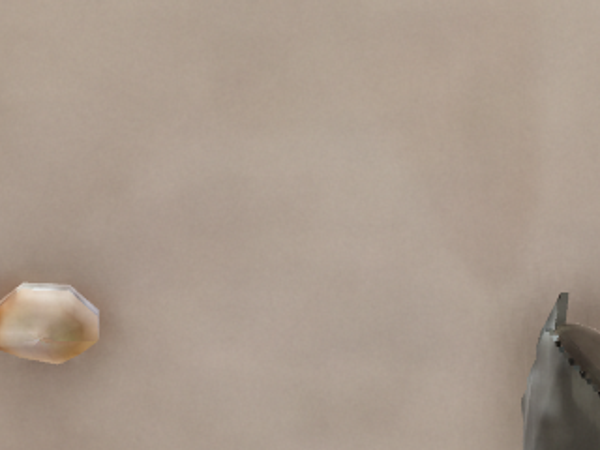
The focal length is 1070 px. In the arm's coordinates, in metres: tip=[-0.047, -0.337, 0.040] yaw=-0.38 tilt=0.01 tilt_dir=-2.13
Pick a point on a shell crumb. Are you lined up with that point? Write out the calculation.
Shell crumb: pixel (25, 321)
Going straight down, the gripper lands at: (205, 303)
Error right in the image: about -0.017 m
Error up in the image: about 0.001 m
Image right, in the arm's axes = (cos(yaw), sin(yaw)) = (cos(-0.38), sin(-0.38)) = (0.929, -0.371)
Image up, in the arm's axes = (-sin(yaw), cos(yaw)) = (0.371, 0.929)
Move = error right * image right + error up * image up = -0.017 * (0.929, -0.371) + 0.001 * (0.371, 0.929) = (-0.015, 0.007) m
Target = tip + move = (-0.047, -0.337) + (-0.015, 0.007) = (-0.062, -0.330) m
Distance to move = sqrt((-0.015)^2 + 0.007^2) = 0.017 m
Lined up (within 0.02 m)? 0.017 < 0.02, so yes
